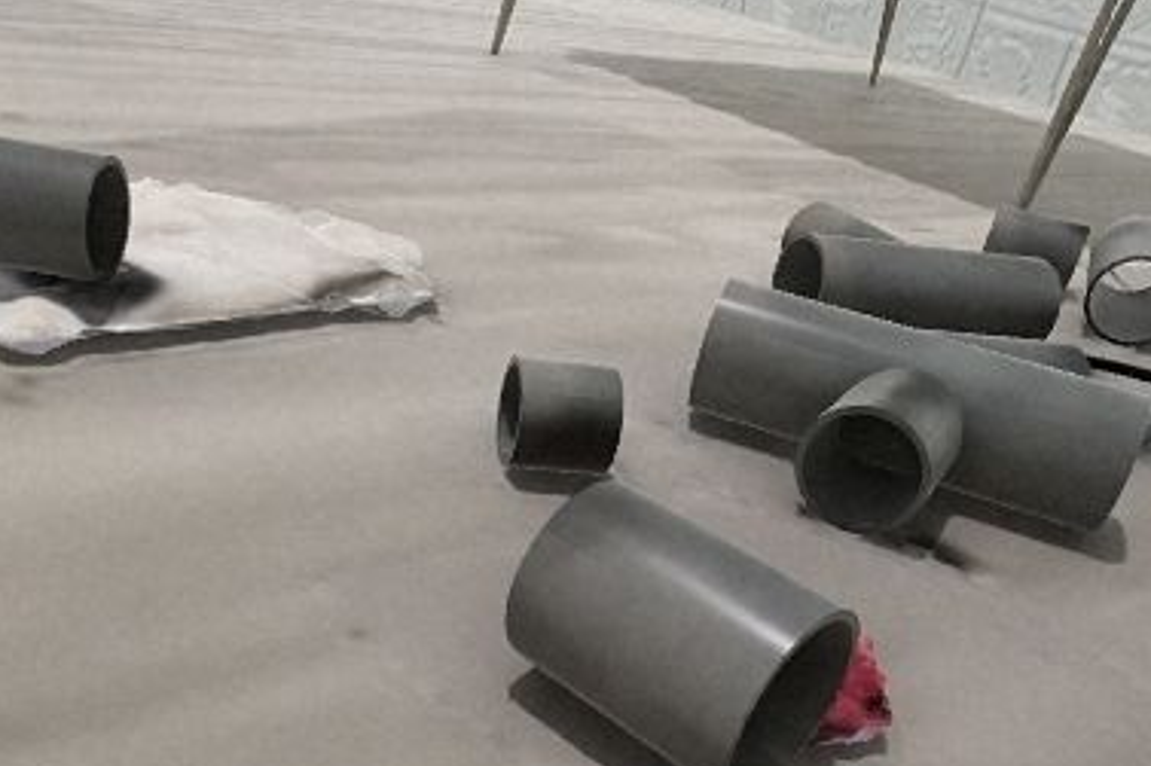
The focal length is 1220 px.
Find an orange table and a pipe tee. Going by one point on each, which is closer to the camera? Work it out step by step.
Orange table: pixel (1100, 50), depth: about 52.1 cm
Pipe tee: pixel (883, 444), depth: about 29.6 cm
Comparison: 29.6 < 52.1
Answer: pipe tee
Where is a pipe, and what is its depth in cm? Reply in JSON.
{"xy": [41, 227], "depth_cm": 27.9}
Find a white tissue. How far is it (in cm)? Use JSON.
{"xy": [297, 267], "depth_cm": 33.6}
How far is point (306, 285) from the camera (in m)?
0.333
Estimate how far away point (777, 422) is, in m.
0.306
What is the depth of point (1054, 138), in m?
0.531
